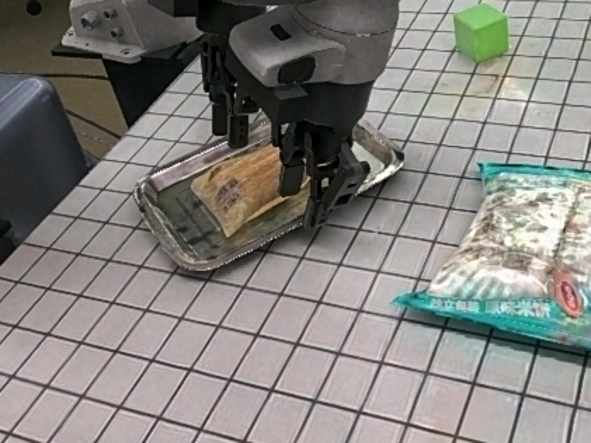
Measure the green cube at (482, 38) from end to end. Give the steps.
Physical size ≈ 7.0 cm
Edges: (479, 4), (484, 60)
Size in the image = √((484 - 479)² + (60 - 4)²) = 56 px
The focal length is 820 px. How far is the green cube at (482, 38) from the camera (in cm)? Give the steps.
Distance = focal length × physical size / size in the image = 820 × 7.0 / 56 = 102.5 cm
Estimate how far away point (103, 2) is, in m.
1.126
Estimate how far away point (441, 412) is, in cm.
61.2
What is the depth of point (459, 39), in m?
1.012
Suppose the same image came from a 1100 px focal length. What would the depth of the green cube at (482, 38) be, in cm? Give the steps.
Distance = focal length × physical size / size in the image = 1100 × 7.0 / 56 = 137.5 cm
